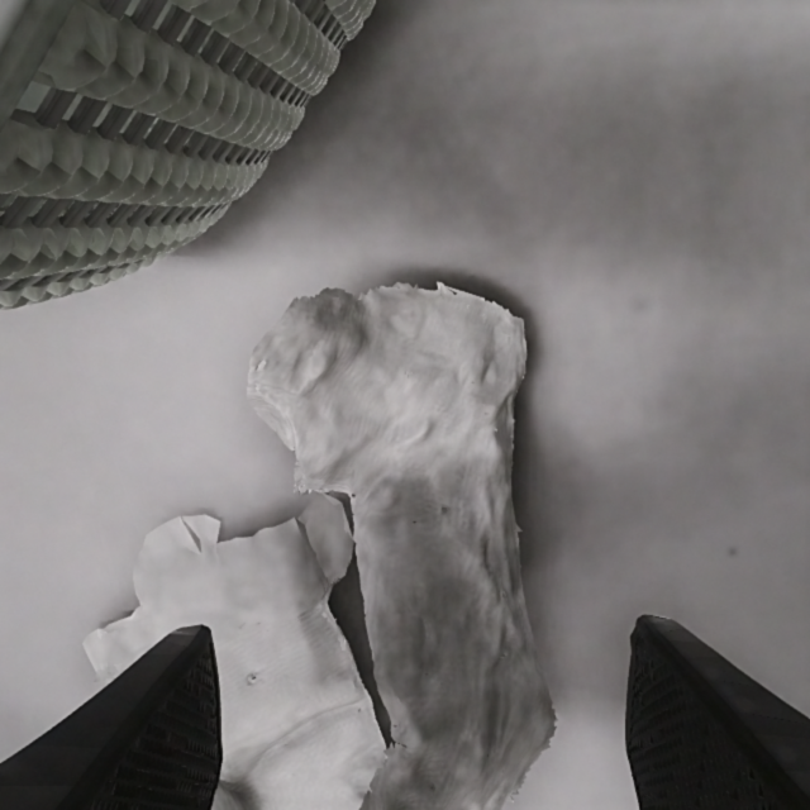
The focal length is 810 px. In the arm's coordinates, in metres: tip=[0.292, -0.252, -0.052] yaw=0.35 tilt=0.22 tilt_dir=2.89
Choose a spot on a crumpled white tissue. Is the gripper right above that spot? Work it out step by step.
Crumpled white tissue: at (385, 438)
Going straight down, the gripper lands at: (431, 653)
Error right in the picture ≈ -0.008 m
Error up in the picture ≈ 0.033 m
Picture right, in the arm's axes = (cos(yaw), sin(yaw)) = (cos(0.35), sin(0.35)) = (0.939, 0.343)
Picture up, in the arm's axes = (-sin(yaw), cos(yaw)) = (-0.343, 0.939)
Move = error right · picture right + error up · picture up = -0.008 · (0.939, 0.343) + 0.033 · (-0.343, 0.939) = (-0.019, 0.028) m
New position = tip + move = (0.292, -0.252) + (-0.019, 0.028) = (0.273, -0.224) m
Distance to move = √((-0.019)² + 0.028²) = 0.034 m
Lined up (within 0.02 m)? 0.034 ≥ 0.02, so no
